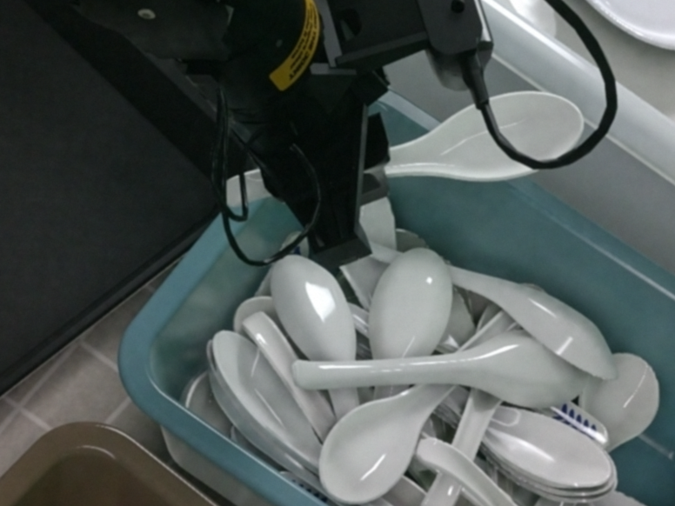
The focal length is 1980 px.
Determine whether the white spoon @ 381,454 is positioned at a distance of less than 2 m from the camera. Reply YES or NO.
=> YES.
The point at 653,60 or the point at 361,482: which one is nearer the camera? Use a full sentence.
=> The point at 653,60 and the point at 361,482 differ in depth, and the closer of them is the point at 361,482.
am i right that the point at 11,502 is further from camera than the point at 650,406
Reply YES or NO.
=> NO.
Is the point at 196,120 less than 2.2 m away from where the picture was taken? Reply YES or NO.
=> YES.
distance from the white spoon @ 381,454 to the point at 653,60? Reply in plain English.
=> Straight-line distance, the white spoon @ 381,454 to the point at 653,60: 0.321 m.
